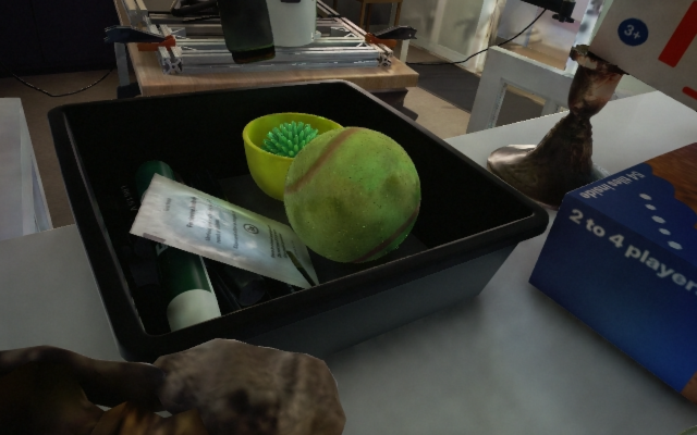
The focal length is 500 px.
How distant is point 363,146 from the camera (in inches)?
8.33

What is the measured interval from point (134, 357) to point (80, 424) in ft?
0.216

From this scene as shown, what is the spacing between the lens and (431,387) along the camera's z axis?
19.3 centimetres

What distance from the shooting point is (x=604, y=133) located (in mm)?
439

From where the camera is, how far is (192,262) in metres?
0.190

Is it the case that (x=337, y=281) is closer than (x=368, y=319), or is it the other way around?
(x=337, y=281)

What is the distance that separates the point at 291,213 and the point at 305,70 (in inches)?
36.55

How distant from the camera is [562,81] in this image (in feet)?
3.176

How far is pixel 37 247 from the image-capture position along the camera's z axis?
0.232 metres

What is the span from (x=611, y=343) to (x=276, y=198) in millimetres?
178

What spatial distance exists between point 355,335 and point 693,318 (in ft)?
0.420

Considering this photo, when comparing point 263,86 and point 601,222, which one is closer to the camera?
point 601,222

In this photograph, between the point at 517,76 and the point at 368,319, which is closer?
the point at 368,319

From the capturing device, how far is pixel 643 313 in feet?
0.675

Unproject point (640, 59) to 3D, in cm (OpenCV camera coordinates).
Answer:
(16.1, -8.7, 27.6)

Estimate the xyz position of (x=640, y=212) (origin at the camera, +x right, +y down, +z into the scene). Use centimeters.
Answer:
(12.5, -0.2, 21.4)

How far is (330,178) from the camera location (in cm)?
20.6
